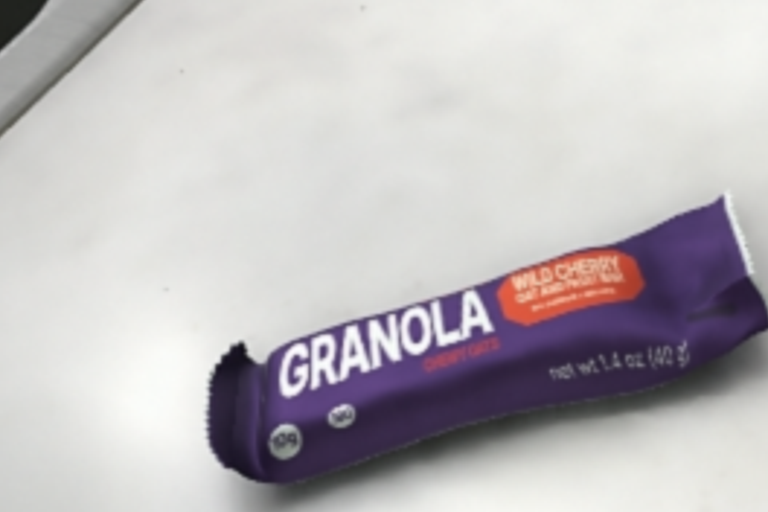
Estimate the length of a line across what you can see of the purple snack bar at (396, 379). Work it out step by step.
Physical size: about 13.9 cm
Edges: (206, 439), (750, 270)
Size in the image = sqrt((750 - 206)^2 + (439 - 270)^2) = 570 px
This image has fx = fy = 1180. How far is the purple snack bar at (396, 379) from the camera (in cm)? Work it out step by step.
Depth = focal length * physical size / size in the image = 1180 * 13.9 / 570 = 28.8 cm
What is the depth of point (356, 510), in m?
0.29
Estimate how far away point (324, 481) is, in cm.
29.7
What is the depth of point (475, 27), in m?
0.40
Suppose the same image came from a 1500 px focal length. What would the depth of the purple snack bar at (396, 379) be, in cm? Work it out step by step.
Depth = focal length * physical size / size in the image = 1500 * 13.9 / 570 = 36.6 cm
